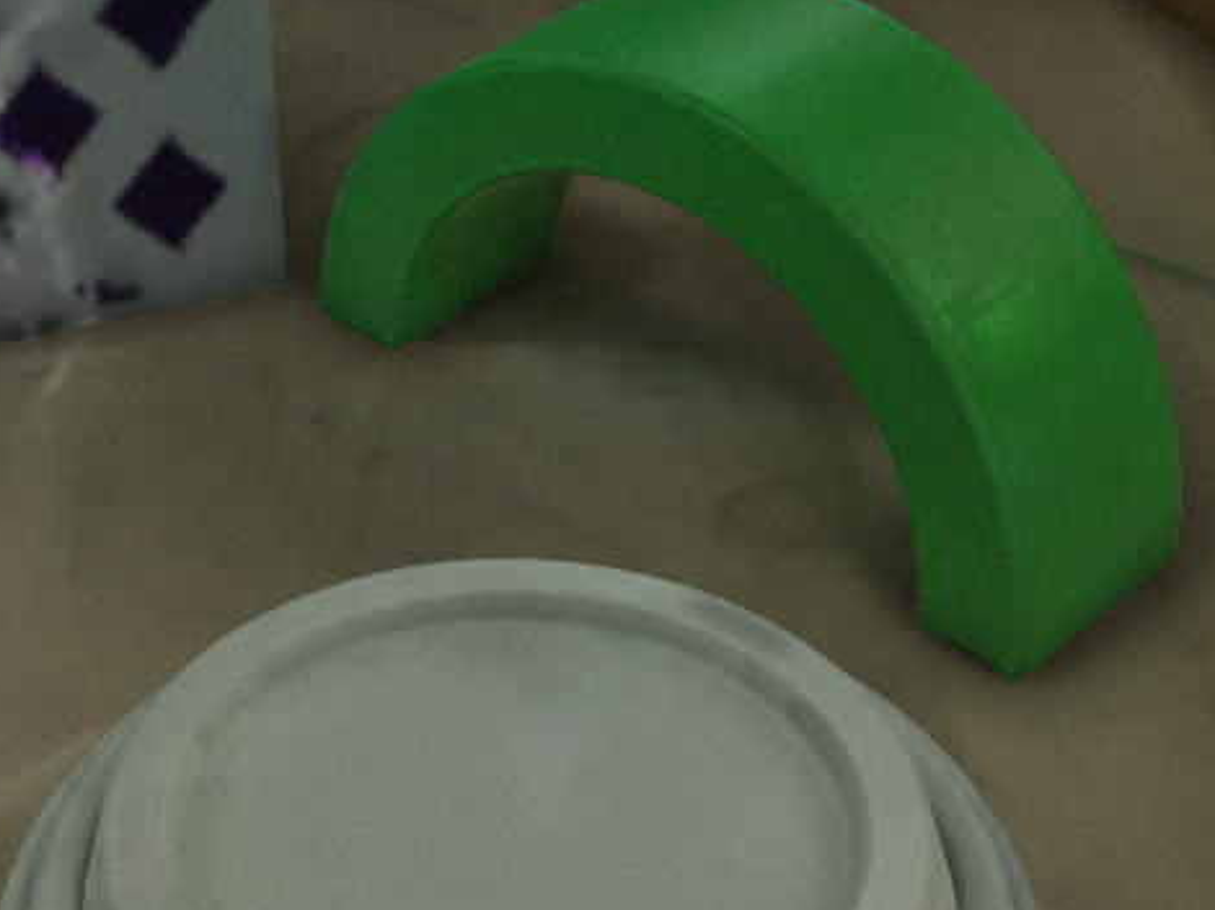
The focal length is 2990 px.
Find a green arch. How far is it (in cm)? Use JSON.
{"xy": [996, 399], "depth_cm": 41.7}
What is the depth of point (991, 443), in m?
0.416
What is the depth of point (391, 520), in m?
0.469
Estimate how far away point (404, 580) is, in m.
0.264
